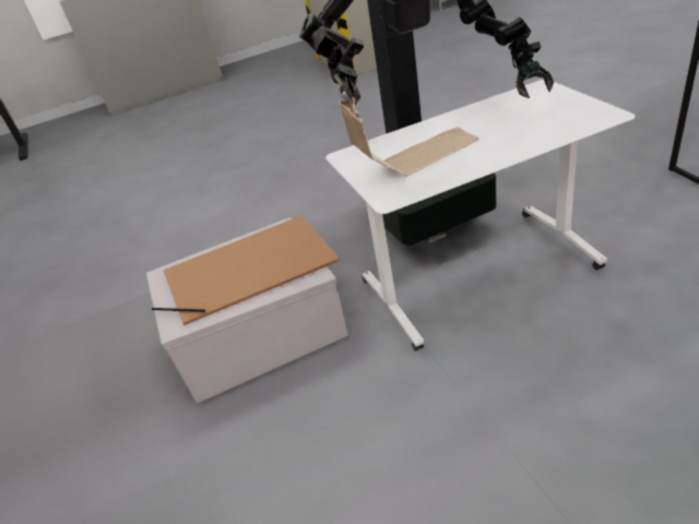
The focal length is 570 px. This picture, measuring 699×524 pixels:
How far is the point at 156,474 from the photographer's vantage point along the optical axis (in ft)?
7.56

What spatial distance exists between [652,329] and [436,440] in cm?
108.9

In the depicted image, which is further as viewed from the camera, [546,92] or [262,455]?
[546,92]

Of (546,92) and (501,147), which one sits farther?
(546,92)

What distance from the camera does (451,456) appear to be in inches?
84.53

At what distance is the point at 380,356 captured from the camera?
260.2 cm

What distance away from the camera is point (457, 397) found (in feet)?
7.72

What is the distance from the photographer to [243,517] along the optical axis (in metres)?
2.09

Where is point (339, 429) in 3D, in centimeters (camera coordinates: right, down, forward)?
(-4.3, 68.9, 232.8)

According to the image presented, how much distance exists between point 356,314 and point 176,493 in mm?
1146

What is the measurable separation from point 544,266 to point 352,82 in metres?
1.44

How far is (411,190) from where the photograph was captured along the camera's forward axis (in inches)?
85.96

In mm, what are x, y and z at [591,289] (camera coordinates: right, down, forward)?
(1157, 133, 2710)

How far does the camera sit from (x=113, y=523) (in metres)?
2.17

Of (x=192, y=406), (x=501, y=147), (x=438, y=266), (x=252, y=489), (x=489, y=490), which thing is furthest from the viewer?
(x=438, y=266)

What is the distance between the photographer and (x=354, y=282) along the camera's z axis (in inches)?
120.00

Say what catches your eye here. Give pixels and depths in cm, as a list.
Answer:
- folded beige towel (410, 159): 235.8 cm
- white box (275, 320): 249.1 cm
- brown board (204, 290): 252.1 cm

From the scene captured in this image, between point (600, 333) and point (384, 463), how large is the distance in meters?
1.12
